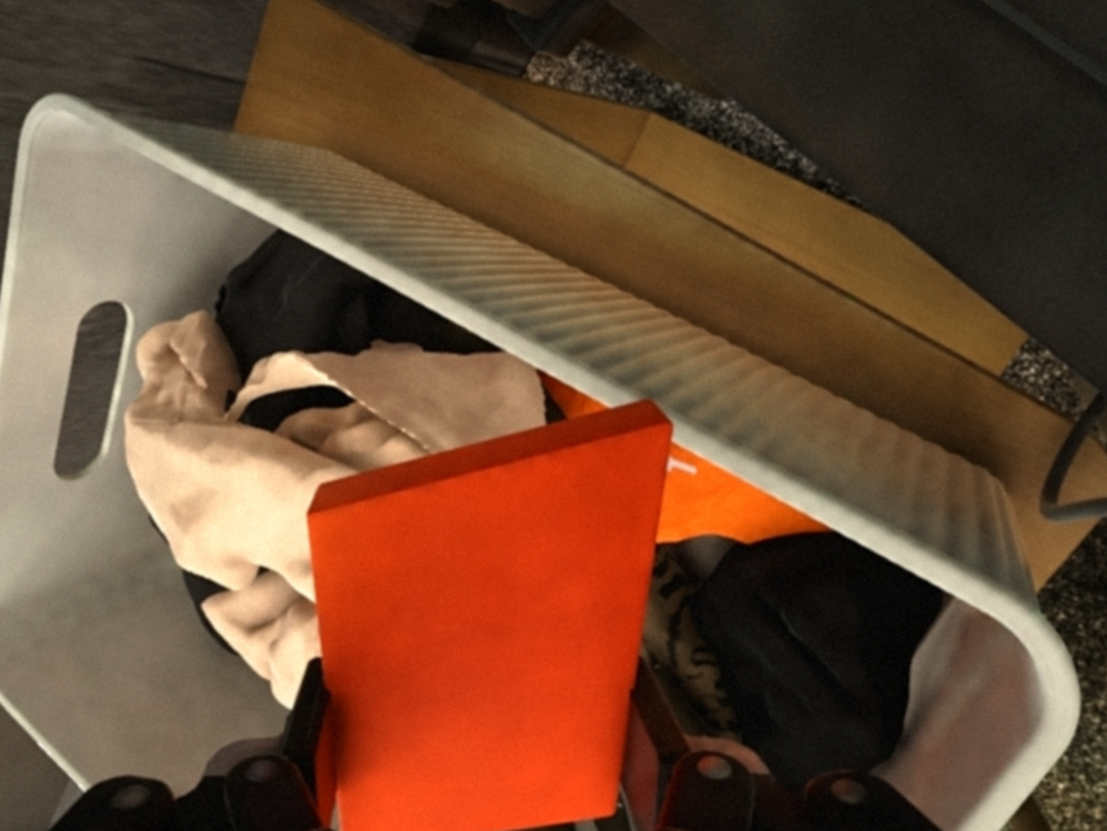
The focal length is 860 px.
The range from the camera to the orange block is 6 inches.
